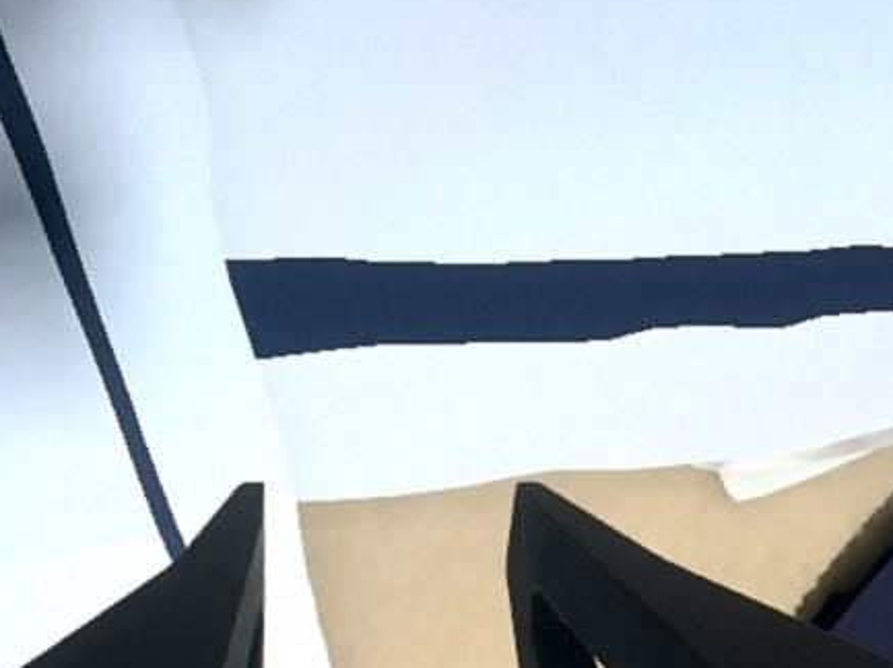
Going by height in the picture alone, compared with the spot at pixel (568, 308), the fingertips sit lower.
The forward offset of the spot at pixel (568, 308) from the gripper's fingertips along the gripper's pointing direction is 106 mm.
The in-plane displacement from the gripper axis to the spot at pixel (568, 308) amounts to 48 mm to the right and 22 mm down.
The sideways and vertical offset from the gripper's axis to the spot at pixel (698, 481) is 99 mm to the right and 91 mm down.
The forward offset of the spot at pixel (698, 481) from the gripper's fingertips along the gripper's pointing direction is 139 mm.
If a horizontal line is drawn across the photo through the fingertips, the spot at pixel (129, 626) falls below it.
